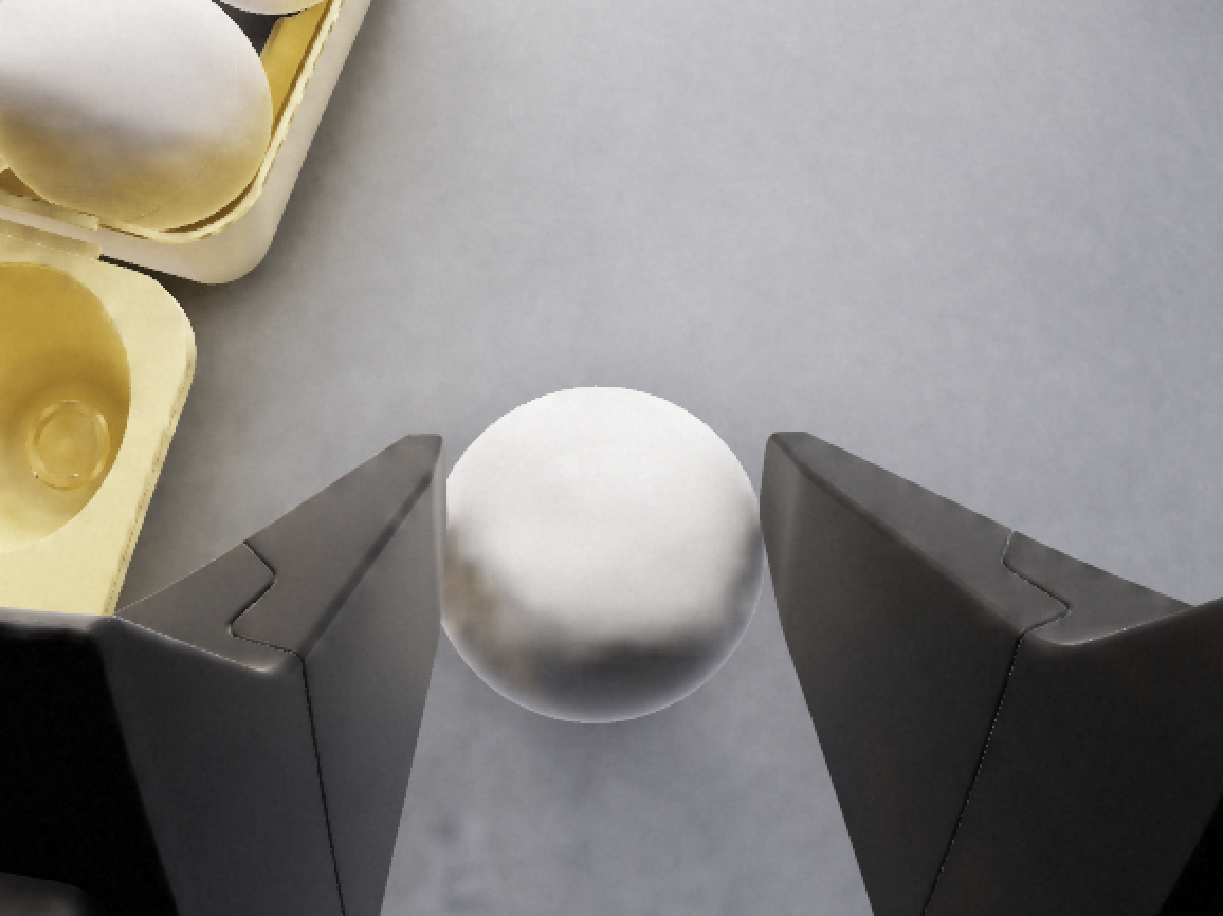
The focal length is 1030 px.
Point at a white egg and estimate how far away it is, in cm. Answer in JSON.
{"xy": [601, 521], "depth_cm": 9.7}
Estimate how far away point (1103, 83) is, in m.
0.18
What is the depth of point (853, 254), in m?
0.17
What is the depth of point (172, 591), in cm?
6.5
